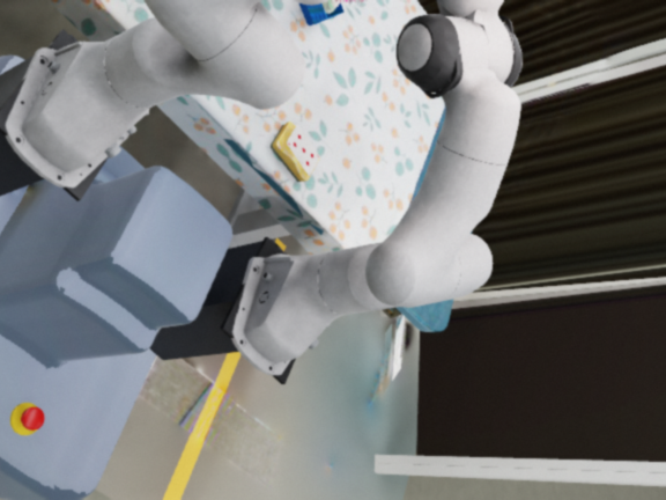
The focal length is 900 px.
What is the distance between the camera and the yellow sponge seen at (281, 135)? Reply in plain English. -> Somewhere near 1.66 m.
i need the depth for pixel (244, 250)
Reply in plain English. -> Depth: 1.67 m.
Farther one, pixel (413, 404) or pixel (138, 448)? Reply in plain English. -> Pixel (413, 404), it's more distant.
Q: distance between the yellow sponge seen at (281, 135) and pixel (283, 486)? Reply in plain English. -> Somewhere around 1.27 m.
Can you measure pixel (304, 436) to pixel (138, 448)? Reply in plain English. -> Just about 0.60 m.
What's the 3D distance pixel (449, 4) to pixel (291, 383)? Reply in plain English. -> approx 1.55 m
